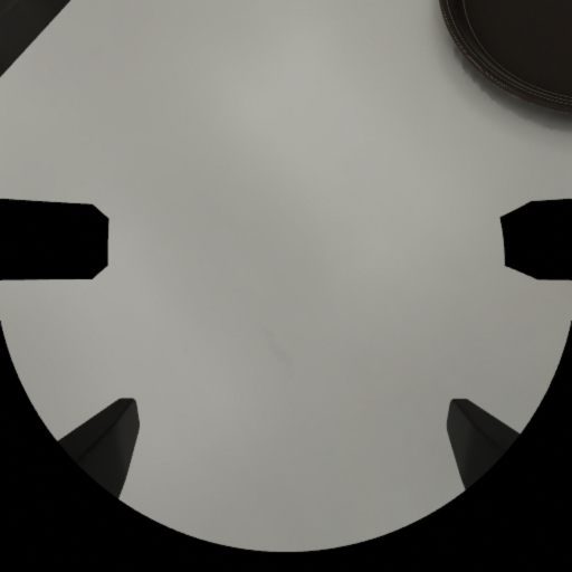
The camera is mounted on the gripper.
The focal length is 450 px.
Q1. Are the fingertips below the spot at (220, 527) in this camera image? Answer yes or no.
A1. No

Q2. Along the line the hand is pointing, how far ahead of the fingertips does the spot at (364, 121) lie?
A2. 12.2 inches

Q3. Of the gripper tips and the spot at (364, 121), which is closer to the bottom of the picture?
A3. The gripper tips

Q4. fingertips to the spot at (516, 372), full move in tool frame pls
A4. 6.5 inches right, 3.9 inches down and 6.8 inches forward

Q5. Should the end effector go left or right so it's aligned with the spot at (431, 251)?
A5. Right

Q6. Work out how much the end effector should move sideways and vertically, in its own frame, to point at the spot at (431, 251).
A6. 4.5 inches right and 1.1 inches down

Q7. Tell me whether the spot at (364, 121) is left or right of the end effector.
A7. Right

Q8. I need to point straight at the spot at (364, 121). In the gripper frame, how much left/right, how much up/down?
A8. 2.6 inches right and 2.6 inches up

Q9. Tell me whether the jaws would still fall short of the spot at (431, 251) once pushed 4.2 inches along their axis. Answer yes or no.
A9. Yes

